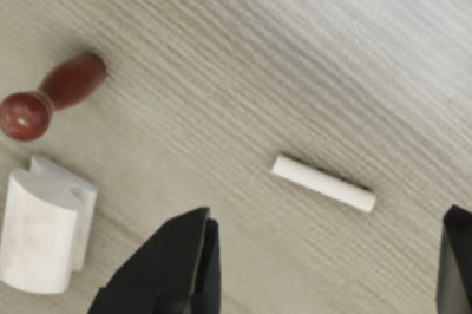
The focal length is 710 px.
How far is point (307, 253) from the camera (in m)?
0.339
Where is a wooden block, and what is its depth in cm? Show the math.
Pixel: (50, 247)
Edges: (33, 292), (57, 164)
Span in pixels = √((57 − 33)² + (292 − 164)²) = 130 px
Real span ≈ 5.9 cm
Distance from the camera = focal length × real span / span in pixels = 710 × 5.9 / 130 = 32.2 cm
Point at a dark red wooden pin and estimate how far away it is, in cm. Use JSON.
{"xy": [80, 67], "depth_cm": 28.6}
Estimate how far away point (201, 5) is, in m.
0.296
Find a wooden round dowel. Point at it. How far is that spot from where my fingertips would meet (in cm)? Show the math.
Where the fingertips would meet: pixel (327, 249), depth ≈ 16.8 cm
Wooden round dowel: pixel (302, 176), depth ≈ 31.4 cm
Forward = object depth − fingertip depth = 31.4 − 16.8 = 14.6 cm
Right of the fingertips ≈ -0.7 cm
Down from the fingertips ≈ -1.7 cm
Total distance = √(forward² + right² + down²) = √(14.6² + (-0.7)² + (-1.7)²) = 14.7 cm
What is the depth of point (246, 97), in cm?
31.0
